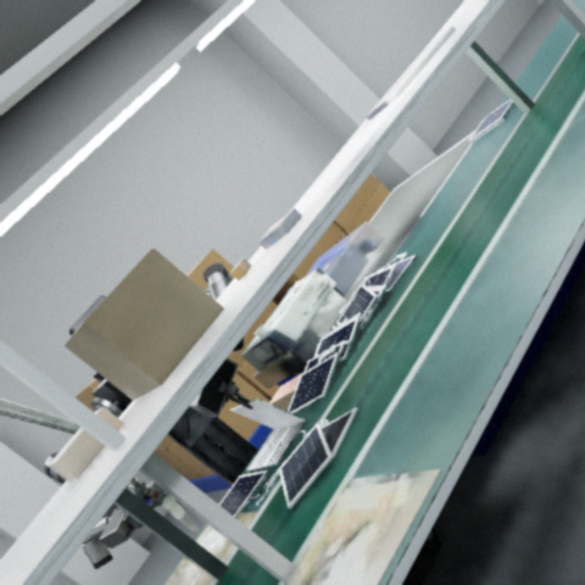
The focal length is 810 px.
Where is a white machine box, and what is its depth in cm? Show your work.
Position in the image: (301, 313)
Edges: (255, 367), (324, 273)
Span in the image = sqrt((324 - 255)^2 + (367 - 273)^2) = 117 px
True span: about 42.8 cm
Depth = focal length * true span / span in the image = 810 * 42.8 / 117 = 296.3 cm
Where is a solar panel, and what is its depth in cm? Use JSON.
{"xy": [495, 115], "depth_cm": 326.8}
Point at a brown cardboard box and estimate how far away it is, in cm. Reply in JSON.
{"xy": [141, 321], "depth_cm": 175.0}
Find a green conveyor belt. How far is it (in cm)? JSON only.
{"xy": [518, 168], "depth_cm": 250.3}
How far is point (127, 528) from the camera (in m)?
2.110
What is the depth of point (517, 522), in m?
2.511
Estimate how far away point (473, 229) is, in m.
2.411
